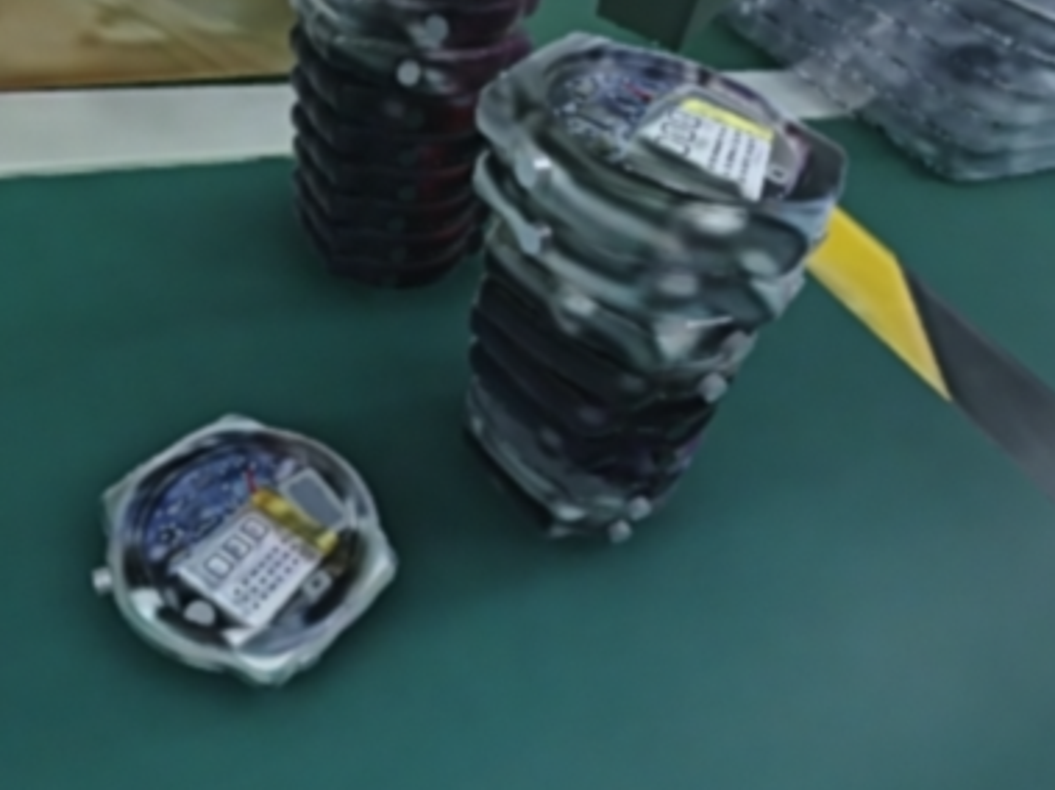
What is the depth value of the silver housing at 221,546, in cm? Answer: 13
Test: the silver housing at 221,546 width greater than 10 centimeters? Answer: no
